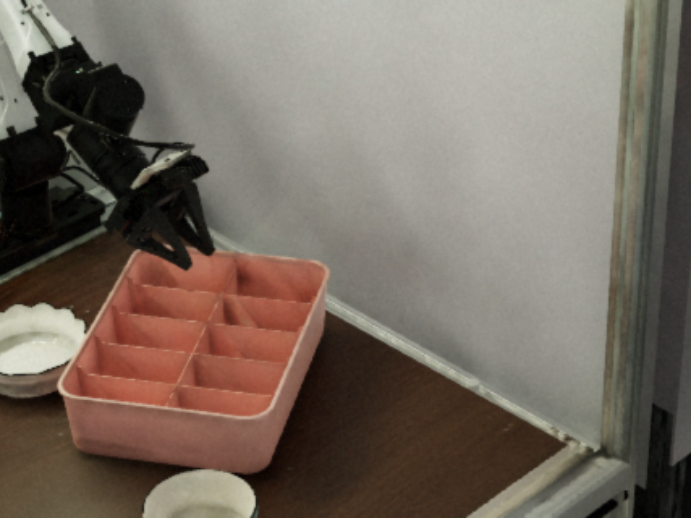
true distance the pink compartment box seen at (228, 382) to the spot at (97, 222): 0.4 m
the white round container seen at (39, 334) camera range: 2.3 m
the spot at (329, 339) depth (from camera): 2.3 m
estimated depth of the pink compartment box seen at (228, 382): 2.2 m
